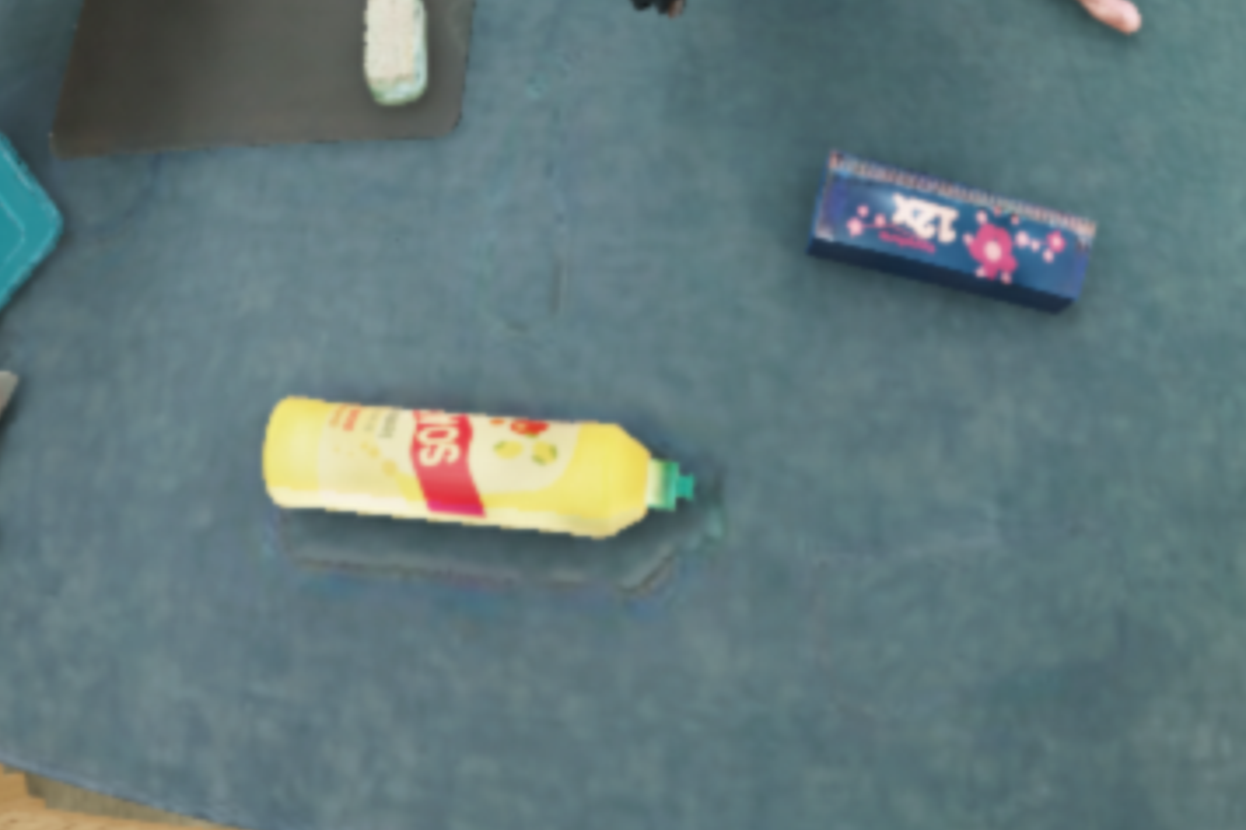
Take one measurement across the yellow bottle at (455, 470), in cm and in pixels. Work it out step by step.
Real size ≈ 5.5 cm
Edges: (451, 521), (460, 413)
Apparent size = sqrt((460 - 451)^2 + (521 - 413)^2) = 108 px
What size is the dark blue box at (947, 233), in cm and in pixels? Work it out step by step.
Real size ≈ 15.9 cm
Edges: (815, 200), (1084, 268)
Apparent size = sqrt((1084 - 815)^2 + (268 - 200)^2) = 277 px
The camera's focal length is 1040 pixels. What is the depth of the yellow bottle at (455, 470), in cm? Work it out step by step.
Depth = focal length * real size / apparent size = 1040 * 5.5 / 108 = 53.0 cm
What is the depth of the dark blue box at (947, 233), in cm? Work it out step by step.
Depth = focal length * real size / apparent size = 1040 * 15.9 / 277 = 59.7 cm
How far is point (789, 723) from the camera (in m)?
0.552
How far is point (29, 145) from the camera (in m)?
0.576
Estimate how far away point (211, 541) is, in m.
0.545
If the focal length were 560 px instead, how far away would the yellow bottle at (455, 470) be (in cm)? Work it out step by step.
Depth = focal length * real size / apparent size = 560 * 5.5 / 108 = 28.5 cm
